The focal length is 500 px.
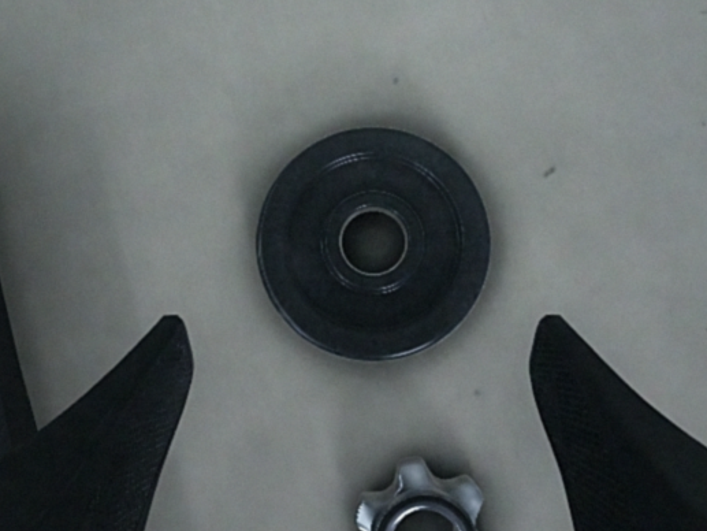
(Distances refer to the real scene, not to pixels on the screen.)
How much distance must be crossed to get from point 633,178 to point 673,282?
0.05 meters

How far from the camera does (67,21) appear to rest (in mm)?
212

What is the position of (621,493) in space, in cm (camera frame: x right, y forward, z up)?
(5.1, 9.7, -4.3)

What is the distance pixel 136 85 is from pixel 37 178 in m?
0.06

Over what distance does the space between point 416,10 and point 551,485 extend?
8.04 inches

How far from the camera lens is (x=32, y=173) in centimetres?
21.0

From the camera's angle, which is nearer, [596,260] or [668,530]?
[668,530]

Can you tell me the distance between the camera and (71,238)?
0.686 ft

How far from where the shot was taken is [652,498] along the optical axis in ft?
0.28

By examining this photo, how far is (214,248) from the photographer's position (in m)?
0.21

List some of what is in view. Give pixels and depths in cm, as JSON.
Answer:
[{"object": "black plate", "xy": [434, 233], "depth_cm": 19.3}, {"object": "silver star nut", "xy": [423, 489], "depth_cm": 18.9}]

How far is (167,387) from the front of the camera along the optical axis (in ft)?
0.43

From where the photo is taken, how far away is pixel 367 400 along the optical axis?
0.669 feet

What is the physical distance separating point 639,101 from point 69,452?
23.0 centimetres

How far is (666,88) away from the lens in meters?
0.20

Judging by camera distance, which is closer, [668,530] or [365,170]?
[668,530]

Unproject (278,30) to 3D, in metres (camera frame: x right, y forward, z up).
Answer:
(-0.033, 0.209, 0.102)
